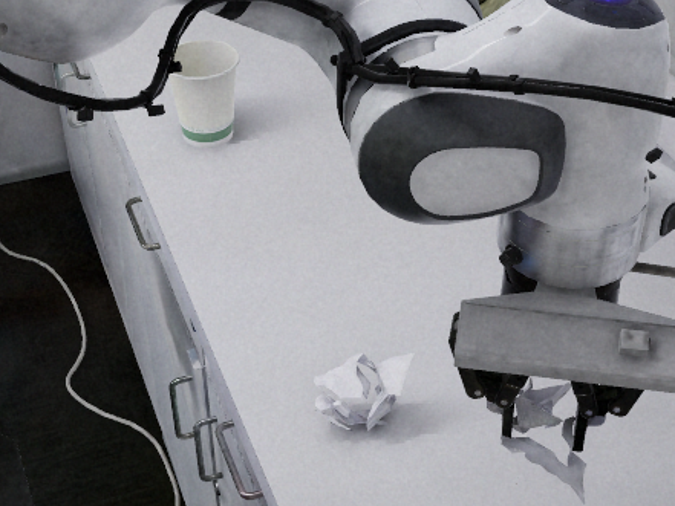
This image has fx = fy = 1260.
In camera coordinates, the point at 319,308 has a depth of 4.2 feet.
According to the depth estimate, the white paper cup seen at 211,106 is 4.8 feet from the camera.
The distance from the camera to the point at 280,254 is 4.4 feet.
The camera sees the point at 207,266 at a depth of 4.4 feet.
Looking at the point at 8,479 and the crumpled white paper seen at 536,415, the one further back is the point at 8,479.
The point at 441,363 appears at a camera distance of 4.0 feet.
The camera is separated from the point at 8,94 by 8.6 feet.
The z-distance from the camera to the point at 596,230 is 2.3 feet.
